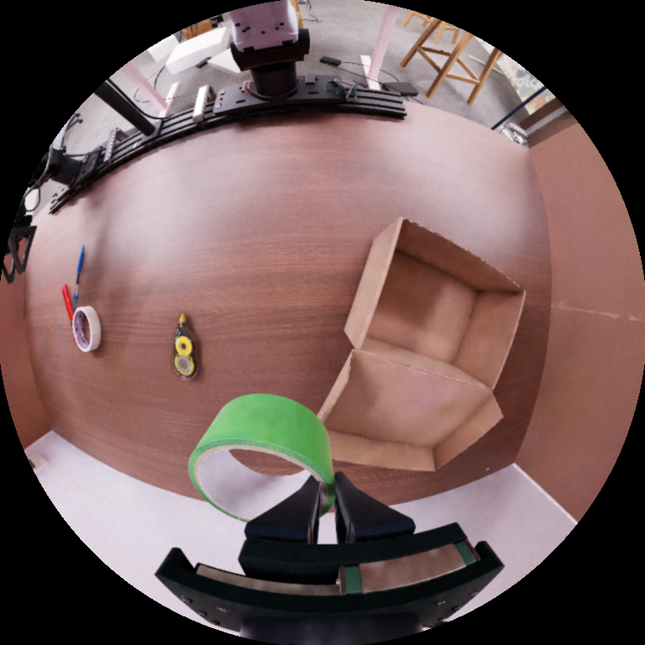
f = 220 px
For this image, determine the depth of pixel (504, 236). 0.282 m
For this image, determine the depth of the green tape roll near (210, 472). 0.113 m
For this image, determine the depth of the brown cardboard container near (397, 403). 0.229 m
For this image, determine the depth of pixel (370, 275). 0.233 m
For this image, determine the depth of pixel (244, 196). 0.267 m
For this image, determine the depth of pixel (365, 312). 0.206 m
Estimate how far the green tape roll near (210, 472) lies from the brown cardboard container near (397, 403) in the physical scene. 0.197 m
